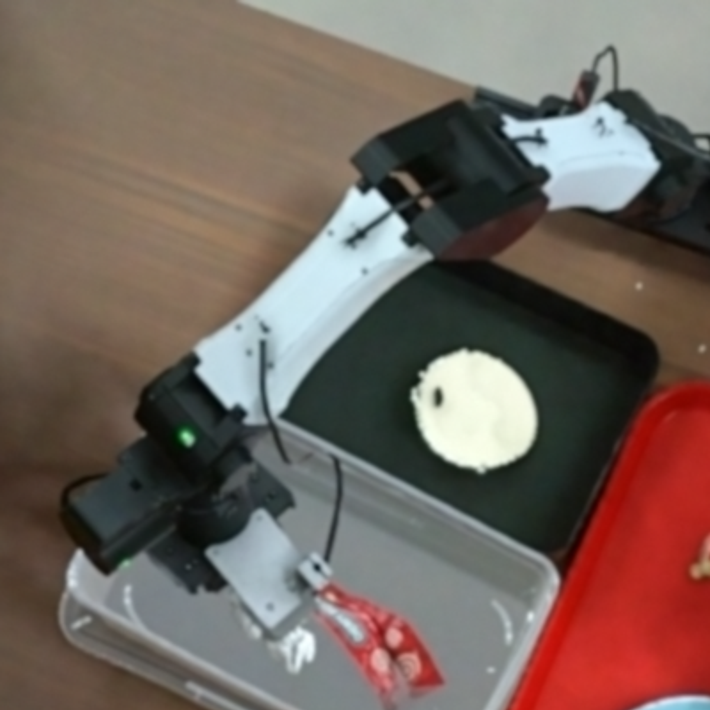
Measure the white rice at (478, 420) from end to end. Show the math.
Real size ≈ 8.8 cm
Edges: (453, 355), (495, 464)
Size in the image = √((495 - 453)² + (464 - 355)²) = 117 px
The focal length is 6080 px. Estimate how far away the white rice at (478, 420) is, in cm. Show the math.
Depth = focal length · real size / size in the image = 6080 · 8.8 / 117 = 457.3 cm
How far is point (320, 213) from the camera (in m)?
4.472
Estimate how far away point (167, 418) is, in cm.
409.2
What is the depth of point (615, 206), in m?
4.299
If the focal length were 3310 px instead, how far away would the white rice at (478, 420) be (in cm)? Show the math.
Depth = focal length · real size / size in the image = 3310 · 8.8 / 117 = 249.0 cm
